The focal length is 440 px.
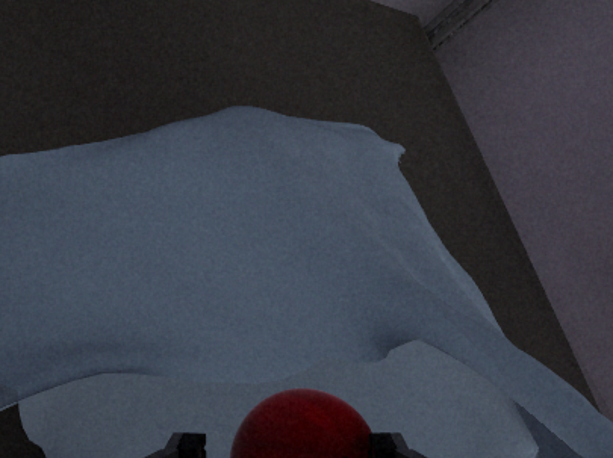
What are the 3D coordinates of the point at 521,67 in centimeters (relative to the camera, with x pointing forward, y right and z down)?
(58.2, 27.1, -20.2)

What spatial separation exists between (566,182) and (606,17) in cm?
18.1

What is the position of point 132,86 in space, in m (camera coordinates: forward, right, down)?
(0.286, -0.112, -0.090)

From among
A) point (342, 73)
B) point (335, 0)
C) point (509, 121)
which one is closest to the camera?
point (342, 73)

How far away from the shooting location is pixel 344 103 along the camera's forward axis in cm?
42.6

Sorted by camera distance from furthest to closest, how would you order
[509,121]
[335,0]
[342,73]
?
[509,121]
[335,0]
[342,73]

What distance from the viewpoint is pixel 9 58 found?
0.244m

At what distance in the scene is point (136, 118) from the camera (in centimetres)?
27.8

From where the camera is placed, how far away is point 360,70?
1.537ft

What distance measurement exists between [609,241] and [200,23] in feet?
1.670

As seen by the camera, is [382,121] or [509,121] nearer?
[382,121]

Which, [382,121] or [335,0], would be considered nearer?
[382,121]

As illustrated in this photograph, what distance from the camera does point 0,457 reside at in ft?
0.558

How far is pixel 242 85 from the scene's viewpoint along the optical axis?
13.78 inches

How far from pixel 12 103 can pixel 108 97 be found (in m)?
0.053

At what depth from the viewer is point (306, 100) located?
0.392m

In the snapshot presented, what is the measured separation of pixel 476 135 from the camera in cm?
63.3

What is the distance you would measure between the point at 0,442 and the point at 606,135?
0.621 m

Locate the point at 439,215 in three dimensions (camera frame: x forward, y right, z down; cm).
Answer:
(45.3, 13.5, -1.2)

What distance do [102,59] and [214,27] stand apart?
107mm

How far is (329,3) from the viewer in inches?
18.94

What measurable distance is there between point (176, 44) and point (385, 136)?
8.47 inches
